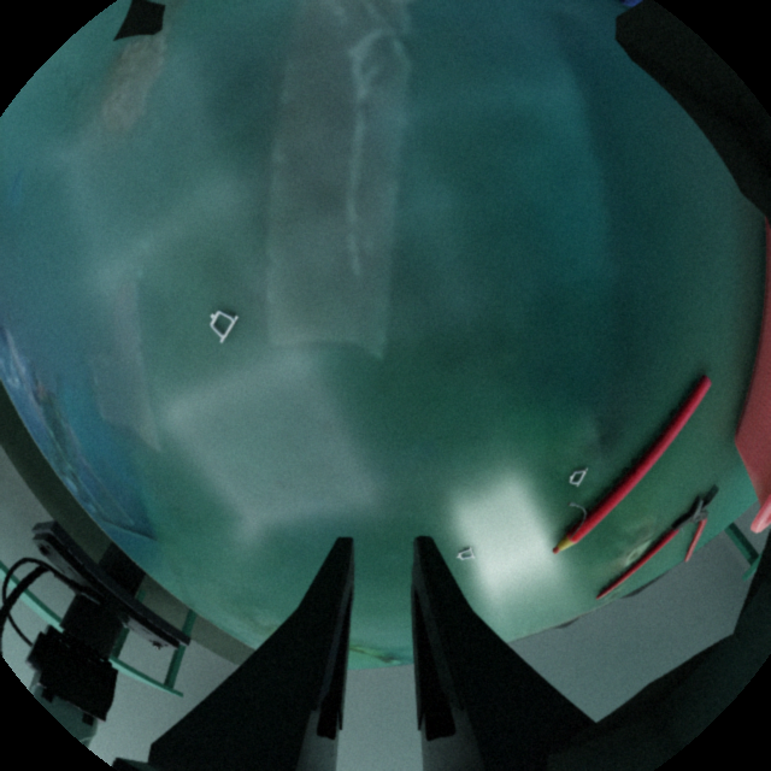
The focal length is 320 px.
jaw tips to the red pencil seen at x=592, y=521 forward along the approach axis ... 0.038 metres
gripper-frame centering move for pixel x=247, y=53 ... Left: 0.048 metres and up: 0.163 metres
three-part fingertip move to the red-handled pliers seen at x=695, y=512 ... Right: 0.255 metres, down: 0.079 metres and forward: 0.040 metres
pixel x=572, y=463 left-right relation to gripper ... Right
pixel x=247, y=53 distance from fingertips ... 0.176 metres
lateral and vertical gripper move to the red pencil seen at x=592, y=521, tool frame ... Right: 0.119 metres and down: 0.049 metres
